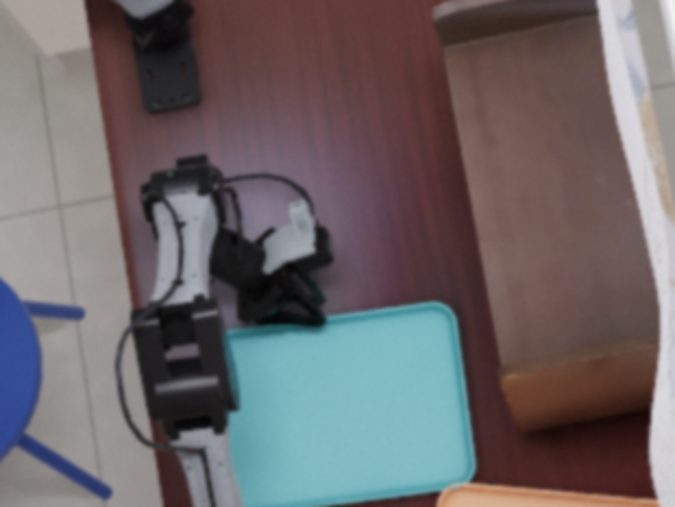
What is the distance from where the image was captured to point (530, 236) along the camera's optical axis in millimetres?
2698

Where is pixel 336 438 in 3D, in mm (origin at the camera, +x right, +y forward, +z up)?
(-1, 2939, -211)

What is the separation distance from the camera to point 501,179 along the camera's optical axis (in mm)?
2715

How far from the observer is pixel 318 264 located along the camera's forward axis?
284.6cm

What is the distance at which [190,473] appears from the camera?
8.808 ft

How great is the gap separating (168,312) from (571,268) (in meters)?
0.423

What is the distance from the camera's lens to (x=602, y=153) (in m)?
2.706

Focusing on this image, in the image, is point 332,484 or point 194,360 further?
point 332,484

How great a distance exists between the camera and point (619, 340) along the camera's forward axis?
266.2 centimetres

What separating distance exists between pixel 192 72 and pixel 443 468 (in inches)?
21.79

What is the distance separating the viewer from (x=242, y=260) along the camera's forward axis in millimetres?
2855

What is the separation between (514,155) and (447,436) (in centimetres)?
37.9

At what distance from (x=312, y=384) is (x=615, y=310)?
437 mm

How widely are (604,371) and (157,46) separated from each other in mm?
722

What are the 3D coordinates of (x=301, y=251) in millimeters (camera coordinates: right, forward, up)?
(-40, 2837, 2)

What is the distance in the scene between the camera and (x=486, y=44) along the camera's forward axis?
9.018ft

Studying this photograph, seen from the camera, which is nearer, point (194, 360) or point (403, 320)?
point (194, 360)

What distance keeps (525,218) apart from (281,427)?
1.413 feet

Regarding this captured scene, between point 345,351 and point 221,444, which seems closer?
point 221,444

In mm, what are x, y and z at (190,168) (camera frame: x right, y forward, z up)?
(-160, 2793, 92)

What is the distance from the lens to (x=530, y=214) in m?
2.703
